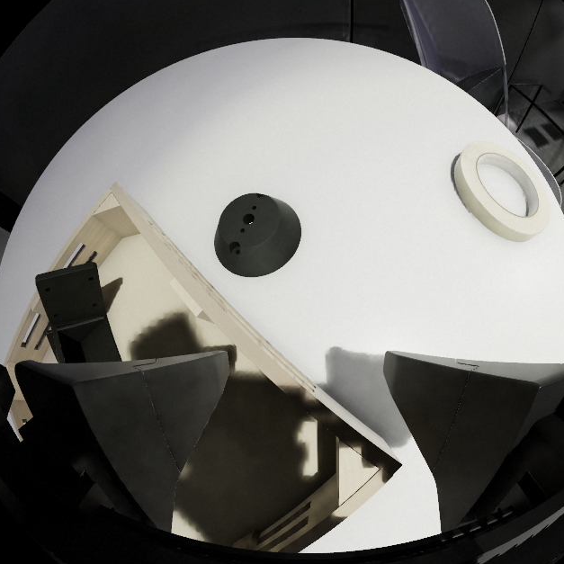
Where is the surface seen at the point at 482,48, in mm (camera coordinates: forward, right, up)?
(317, 487, 600)

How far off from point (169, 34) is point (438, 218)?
2.858 feet

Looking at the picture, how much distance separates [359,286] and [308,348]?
2.27 inches

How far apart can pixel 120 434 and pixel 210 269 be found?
0.565 ft

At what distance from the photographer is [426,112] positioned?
228 mm

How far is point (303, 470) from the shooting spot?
14.8 centimetres

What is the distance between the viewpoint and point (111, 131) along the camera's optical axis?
325 millimetres

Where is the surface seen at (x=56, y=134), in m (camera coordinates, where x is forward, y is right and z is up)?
(0.554, -0.793, 0.492)

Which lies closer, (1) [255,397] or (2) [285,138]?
(1) [255,397]

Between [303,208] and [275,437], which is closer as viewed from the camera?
[275,437]

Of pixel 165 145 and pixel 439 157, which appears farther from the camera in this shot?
pixel 165 145

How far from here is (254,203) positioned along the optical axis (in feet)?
0.626

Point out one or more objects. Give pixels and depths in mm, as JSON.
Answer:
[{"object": "black angular holder", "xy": [72, 294], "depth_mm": 164}, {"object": "chair", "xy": [432, 13], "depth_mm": 238}, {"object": "cream white masking tape", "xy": [535, 218], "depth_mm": 152}]

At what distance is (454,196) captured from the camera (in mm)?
191

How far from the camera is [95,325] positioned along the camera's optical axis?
0.202m

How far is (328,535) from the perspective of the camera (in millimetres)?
128

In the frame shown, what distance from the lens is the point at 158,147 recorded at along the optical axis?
275 mm

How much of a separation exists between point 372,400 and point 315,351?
0.176 ft
